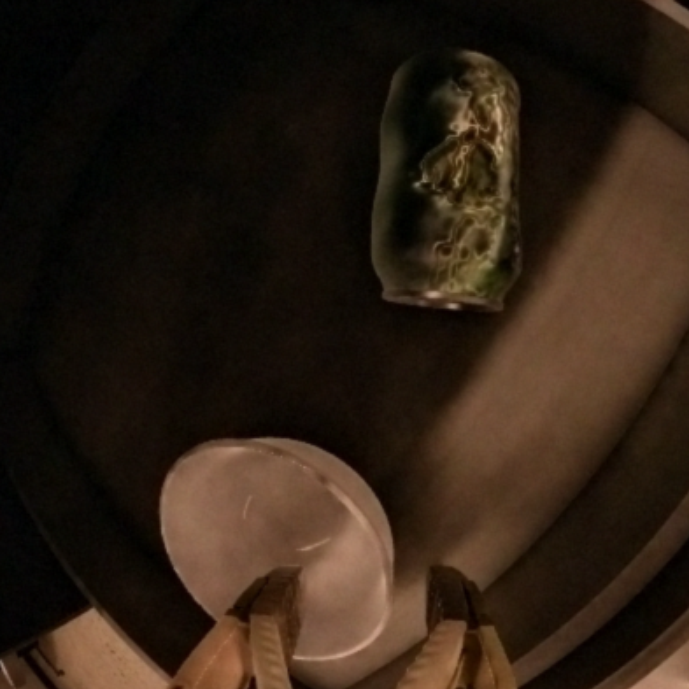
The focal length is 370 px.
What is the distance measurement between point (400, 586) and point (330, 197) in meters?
0.246

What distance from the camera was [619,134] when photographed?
0.504ft

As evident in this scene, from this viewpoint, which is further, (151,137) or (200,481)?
(151,137)

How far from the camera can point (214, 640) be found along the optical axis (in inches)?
3.18

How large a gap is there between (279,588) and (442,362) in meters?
0.135

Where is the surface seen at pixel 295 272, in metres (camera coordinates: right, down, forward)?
(-0.030, -0.043, 0.220)

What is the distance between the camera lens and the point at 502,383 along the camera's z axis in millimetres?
183

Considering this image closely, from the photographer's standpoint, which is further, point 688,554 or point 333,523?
point 333,523

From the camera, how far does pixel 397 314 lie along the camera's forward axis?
7.90 inches

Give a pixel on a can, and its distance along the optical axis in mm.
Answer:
(426, 172), 134 mm

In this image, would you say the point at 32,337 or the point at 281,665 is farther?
the point at 32,337

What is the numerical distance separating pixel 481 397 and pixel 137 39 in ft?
1.410

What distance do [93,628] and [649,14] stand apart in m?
2.095

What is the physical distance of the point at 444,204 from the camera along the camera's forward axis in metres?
0.128

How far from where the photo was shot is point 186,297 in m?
0.248

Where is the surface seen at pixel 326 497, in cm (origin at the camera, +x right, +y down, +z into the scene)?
(-1.1, 8.9, 20.8)

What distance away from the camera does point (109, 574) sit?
0.227 meters

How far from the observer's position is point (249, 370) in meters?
0.231
